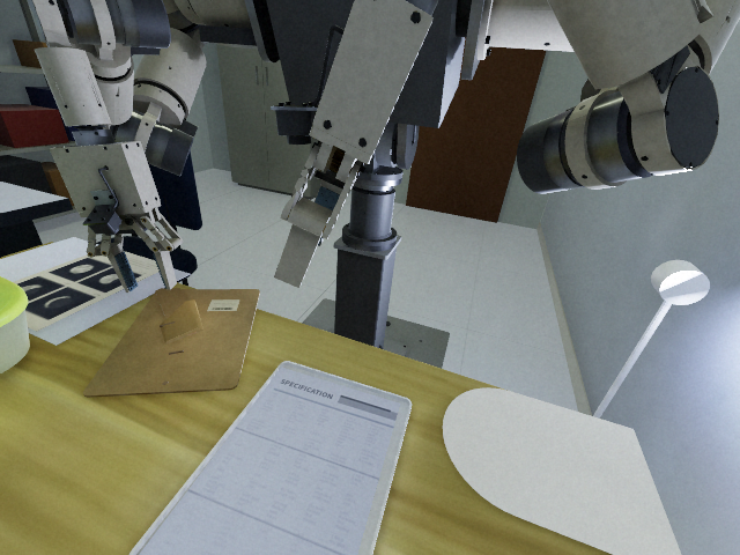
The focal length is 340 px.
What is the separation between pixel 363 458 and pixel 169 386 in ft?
0.765

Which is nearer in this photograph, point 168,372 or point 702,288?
point 168,372

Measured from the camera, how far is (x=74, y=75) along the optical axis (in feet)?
1.179

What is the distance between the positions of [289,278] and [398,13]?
0.175m

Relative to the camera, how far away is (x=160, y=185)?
47.94 inches

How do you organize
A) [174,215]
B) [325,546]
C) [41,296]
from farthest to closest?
[174,215] → [41,296] → [325,546]

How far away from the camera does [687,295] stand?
26.01 inches

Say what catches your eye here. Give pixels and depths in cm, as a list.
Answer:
- white arched board [582, 479]: 33.1 cm
- brown backing board [145, 361]: 41.3 cm
- floor lamp [678, 286]: 65.9 cm

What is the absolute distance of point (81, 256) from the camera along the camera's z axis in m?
0.617

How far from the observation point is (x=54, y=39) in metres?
0.347

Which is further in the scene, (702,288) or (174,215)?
(174,215)

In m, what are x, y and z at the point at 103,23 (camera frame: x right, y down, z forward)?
(-0.280, -0.266, 0.357)

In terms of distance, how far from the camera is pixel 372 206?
2.469 feet

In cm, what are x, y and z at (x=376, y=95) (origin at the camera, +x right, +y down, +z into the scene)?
(0.4, -10.3, 19.2)

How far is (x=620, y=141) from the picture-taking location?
277 millimetres

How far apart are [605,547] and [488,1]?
60.3 centimetres

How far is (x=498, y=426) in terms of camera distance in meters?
0.377

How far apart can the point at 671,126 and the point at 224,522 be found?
0.453 m
